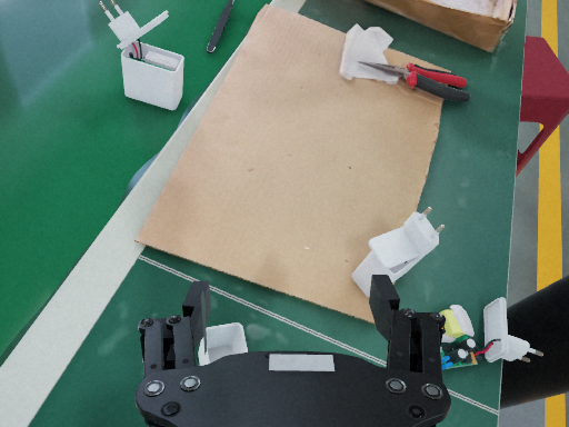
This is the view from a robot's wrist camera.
What is the distance between the camera and the dark grey tweezers @ (222, 22)? Report lengths in centimeters. Answer: Somewhere near 59.5 cm.
Give an estimate of the distance between the white plug @ (395, 251) and the white cloth @ (355, 48). Report lengths in centimeters. Answer: Looks like 35.6 cm.
is the camera less than 74 cm away from the cardboard sheet @ (288, 195)
Yes or no? Answer: yes
Report the depth value at the white cloth @ (355, 48). Report lengths in centimeters. Answer: Around 62.4 cm.
How much distance separates the camera from the spot at (39, 28)? Report lengths in centimeters. Answer: Close to 52.7 cm.
Camera distance of the opened white charger @ (455, 340)? Report lengths in centimeters. Answer: It's 42.4 cm away.
